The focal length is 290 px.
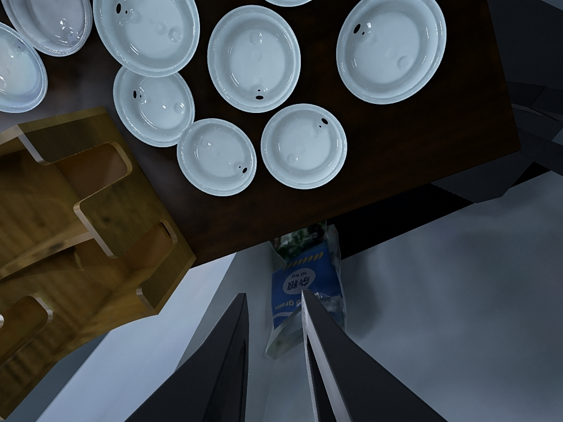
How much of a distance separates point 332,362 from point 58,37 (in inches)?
16.26

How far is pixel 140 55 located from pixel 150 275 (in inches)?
9.21

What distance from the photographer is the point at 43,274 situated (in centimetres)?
33.6

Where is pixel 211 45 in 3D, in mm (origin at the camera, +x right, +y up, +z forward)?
(-67, 159, 281)

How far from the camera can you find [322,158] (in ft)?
1.06

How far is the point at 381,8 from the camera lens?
0.26 meters

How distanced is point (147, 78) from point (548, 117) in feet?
2.85

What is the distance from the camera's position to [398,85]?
283 millimetres

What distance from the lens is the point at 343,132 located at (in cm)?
29.9

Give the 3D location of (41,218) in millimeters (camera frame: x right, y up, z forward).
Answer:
(-286, -9, 350)

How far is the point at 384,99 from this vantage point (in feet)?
0.92

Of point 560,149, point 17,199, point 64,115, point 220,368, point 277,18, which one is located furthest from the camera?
point 560,149

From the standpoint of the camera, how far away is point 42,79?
33.0 cm

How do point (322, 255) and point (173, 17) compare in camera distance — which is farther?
point (322, 255)

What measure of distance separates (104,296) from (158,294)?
0.11m

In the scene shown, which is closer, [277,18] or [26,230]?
[277,18]

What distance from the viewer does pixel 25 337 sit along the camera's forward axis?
390 mm
